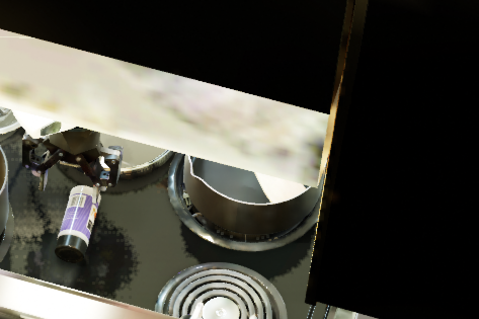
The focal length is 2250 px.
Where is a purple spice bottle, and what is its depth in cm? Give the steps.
Position in the image: (82, 214)
Opposite edges: (65, 210), (95, 218)
Apparent size = sqrt((95 - 65)**2 + (218 - 210)**2) = 31 px
Physical size ~ 4.4 cm
Depth = focal length * physical size / apparent size = 2250 * 4.4 / 31 = 319.4 cm
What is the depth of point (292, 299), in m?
3.250
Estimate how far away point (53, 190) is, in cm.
333.8
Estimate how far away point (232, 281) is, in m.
3.249
